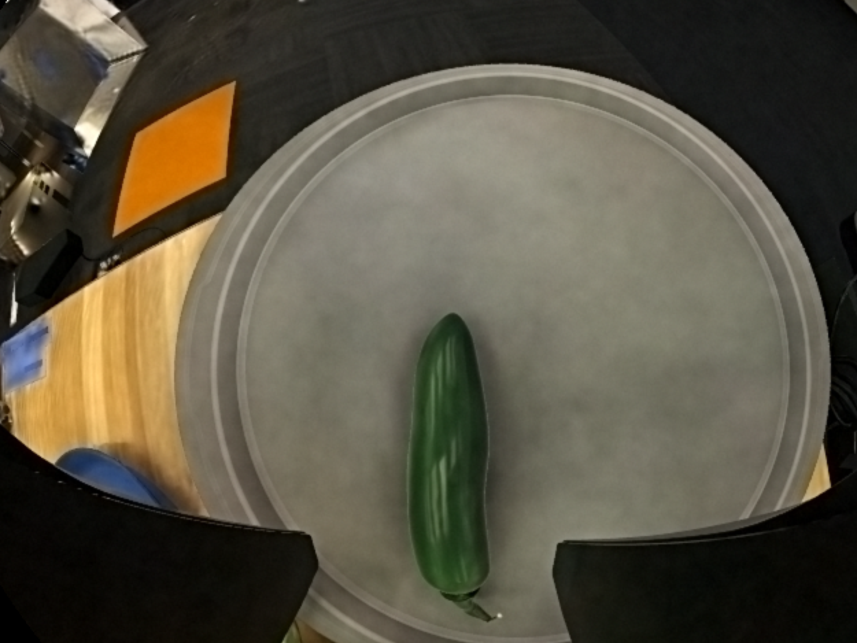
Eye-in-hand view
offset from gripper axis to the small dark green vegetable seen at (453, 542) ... Right by 0.004 meters; down by 0.025 meters.
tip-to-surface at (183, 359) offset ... Left by 0.131 meters; up by 0.022 meters; forward by 0.077 meters.
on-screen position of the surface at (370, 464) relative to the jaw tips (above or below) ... Above.
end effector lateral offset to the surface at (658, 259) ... Right by 0.105 meters.
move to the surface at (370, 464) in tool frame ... Left by 0.032 meters; down by 0.017 meters; forward by 0.070 meters.
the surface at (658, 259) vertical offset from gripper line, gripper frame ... Up by 0.068 meters.
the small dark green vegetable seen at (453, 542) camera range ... 0.108 meters.
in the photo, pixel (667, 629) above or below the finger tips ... Below.
